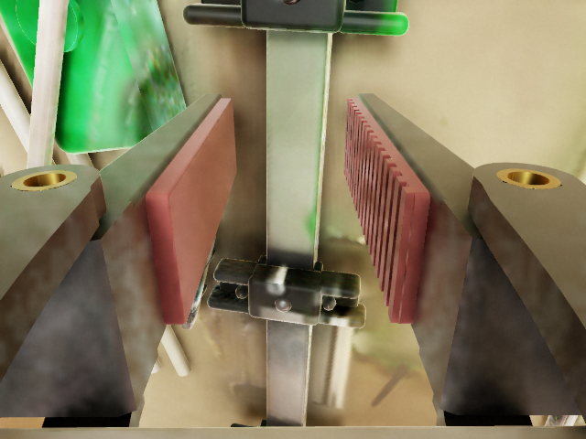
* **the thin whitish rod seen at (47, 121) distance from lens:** 12 cm
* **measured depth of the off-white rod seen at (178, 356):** 20 cm
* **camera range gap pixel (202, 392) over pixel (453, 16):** 9 cm
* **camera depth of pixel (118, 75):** 11 cm
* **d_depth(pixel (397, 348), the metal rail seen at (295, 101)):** 6 cm
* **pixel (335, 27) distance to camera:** 10 cm
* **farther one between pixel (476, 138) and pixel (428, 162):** pixel (476, 138)
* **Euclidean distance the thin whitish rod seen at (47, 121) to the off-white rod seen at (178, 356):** 12 cm
